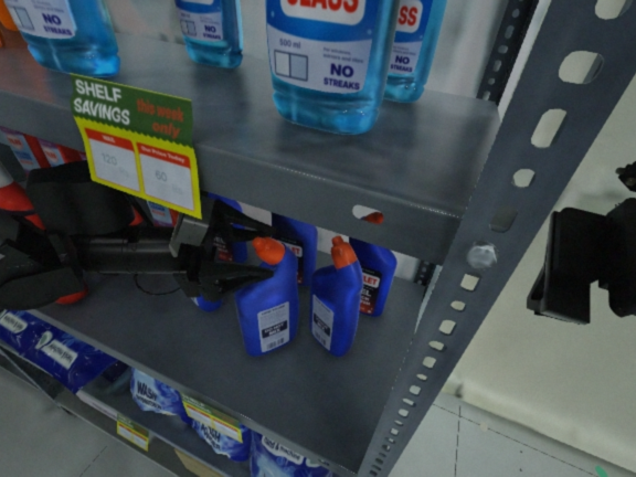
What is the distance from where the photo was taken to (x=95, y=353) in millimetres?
743

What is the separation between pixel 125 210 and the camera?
1.103ft

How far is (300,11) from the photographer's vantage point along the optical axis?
0.178 meters

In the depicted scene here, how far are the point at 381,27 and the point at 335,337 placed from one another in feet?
1.308

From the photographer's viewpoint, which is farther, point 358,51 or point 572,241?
point 358,51

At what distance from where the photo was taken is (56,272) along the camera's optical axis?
317 millimetres

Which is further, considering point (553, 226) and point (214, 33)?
point (214, 33)

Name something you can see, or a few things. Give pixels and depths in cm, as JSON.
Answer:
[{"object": "blue bottle", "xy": [336, 303], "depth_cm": 40.8}]

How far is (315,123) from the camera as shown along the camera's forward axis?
0.701ft

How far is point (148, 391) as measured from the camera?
714mm

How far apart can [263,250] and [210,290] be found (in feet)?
0.250

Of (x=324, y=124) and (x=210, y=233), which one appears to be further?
(x=210, y=233)

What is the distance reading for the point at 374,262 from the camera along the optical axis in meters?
0.471

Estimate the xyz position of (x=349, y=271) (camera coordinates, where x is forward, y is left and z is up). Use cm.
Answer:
(37.5, -4.4, -4.3)

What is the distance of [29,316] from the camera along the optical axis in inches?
34.12

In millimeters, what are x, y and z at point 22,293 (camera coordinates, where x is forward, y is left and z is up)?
(312, 279, -52)

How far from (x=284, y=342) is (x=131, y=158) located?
1.214 feet

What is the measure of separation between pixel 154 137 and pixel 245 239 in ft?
0.769
